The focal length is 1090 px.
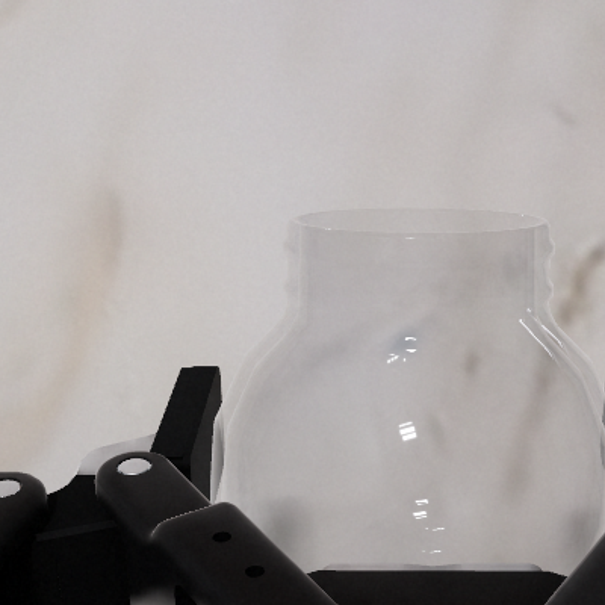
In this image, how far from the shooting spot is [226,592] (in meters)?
0.13

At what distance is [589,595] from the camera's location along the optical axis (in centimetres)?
12.8

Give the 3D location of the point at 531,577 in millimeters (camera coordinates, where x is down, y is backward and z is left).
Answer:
(36, -143, -30)

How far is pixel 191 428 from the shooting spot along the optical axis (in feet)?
0.60

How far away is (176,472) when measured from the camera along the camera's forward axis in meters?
0.17

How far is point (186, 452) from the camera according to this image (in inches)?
6.93

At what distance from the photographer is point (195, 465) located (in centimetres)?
18.0

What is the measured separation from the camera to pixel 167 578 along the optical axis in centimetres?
14.6

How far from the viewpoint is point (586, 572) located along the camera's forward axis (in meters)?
0.13

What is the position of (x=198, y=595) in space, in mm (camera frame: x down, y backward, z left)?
(36, -136, 13)

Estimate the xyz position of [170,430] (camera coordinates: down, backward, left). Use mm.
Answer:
(21, -183, 22)

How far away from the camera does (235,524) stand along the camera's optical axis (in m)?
0.14
